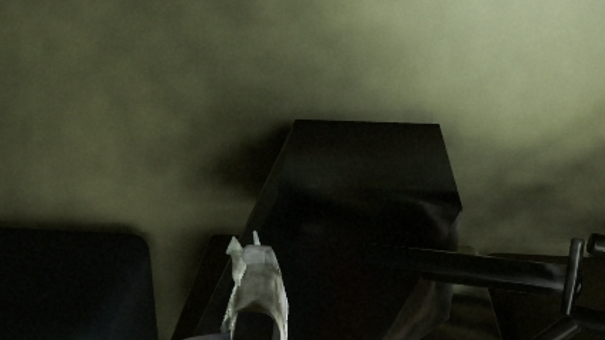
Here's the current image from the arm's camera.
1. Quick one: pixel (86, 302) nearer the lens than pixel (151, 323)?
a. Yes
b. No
a
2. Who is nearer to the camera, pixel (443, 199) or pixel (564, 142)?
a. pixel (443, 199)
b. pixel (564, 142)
a
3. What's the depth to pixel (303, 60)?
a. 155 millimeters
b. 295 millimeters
b
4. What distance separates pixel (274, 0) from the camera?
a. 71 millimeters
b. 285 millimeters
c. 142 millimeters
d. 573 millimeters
b
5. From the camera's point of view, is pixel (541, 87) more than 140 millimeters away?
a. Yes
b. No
a
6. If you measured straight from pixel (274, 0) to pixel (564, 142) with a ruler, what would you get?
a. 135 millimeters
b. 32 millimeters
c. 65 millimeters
a
